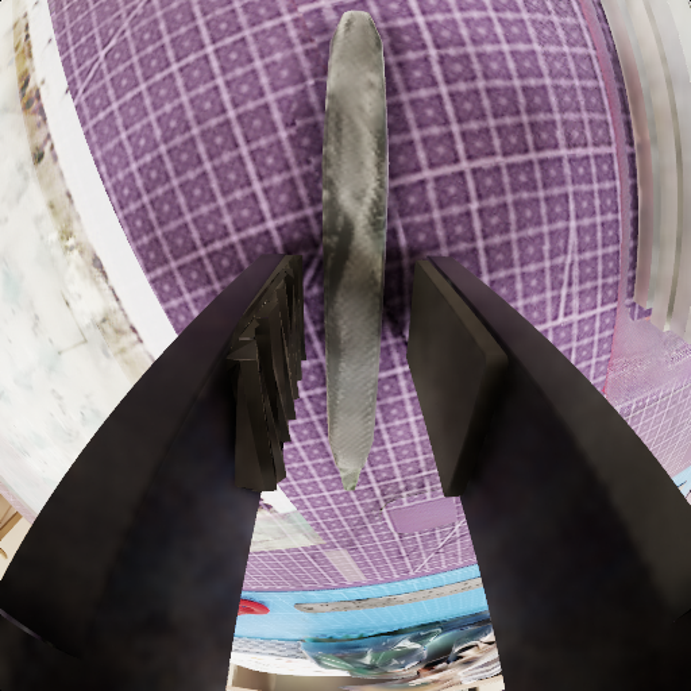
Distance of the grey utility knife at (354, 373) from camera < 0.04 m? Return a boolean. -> False
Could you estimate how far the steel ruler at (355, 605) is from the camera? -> 0.197 m.
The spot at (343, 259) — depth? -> 0.072 m.
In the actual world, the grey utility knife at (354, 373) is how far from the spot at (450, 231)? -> 0.044 m.
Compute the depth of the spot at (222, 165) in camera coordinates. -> 0.069 m.
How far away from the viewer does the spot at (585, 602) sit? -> 0.016 m.
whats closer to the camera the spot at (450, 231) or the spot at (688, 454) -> The spot at (450, 231).
